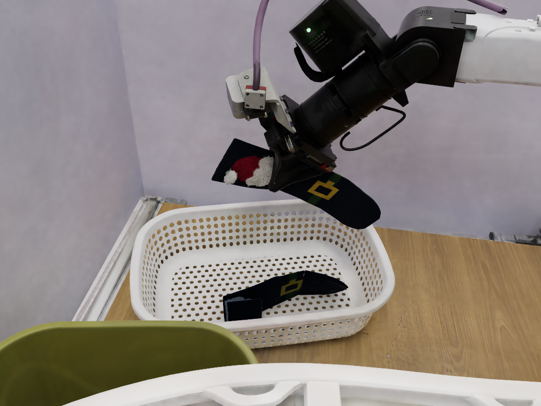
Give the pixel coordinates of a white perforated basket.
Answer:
(300, 249)

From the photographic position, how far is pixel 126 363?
1.852ft

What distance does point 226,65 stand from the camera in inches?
32.97

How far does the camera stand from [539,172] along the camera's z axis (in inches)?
35.14

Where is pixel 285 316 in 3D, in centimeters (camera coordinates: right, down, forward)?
(1.9, 14.4, 65.2)

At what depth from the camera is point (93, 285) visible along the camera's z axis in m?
0.82

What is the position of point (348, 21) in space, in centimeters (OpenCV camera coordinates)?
(7.7, -18.0, 51.2)

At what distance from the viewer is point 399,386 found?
12.4 cm

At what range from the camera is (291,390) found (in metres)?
0.12

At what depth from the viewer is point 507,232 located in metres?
0.98

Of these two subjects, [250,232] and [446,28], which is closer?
[446,28]

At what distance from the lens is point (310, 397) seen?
0.384 feet

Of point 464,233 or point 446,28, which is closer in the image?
point 446,28

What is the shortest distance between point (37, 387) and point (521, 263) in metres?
0.75

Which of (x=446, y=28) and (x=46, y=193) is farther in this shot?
(x=46, y=193)

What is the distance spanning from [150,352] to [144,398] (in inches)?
18.74

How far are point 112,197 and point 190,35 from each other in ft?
0.96

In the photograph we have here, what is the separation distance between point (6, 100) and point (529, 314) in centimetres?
76.4

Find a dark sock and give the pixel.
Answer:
[274,293]
